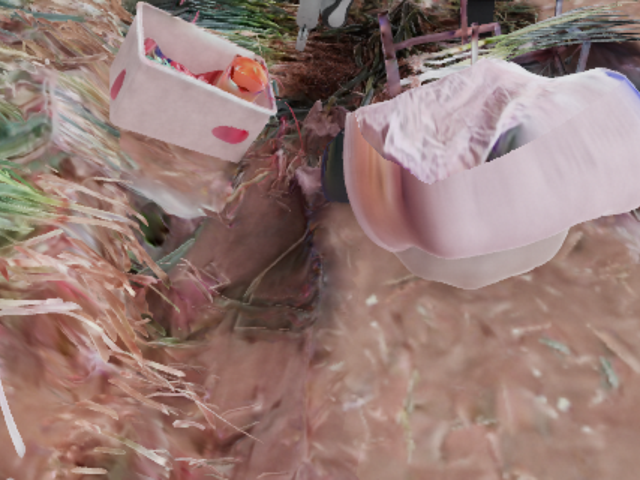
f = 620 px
Input: the camera and the rack at (391, 84) less than 4 metres apart? Yes or no?
Output: yes
Input: What is the distance between the camera and the white plastic basket at (173, 98)? Round it.
Output: 2.1 metres
Input: 3 metres: is the surface at (185, 78) farther than that from the camera? Yes or no?
Output: no
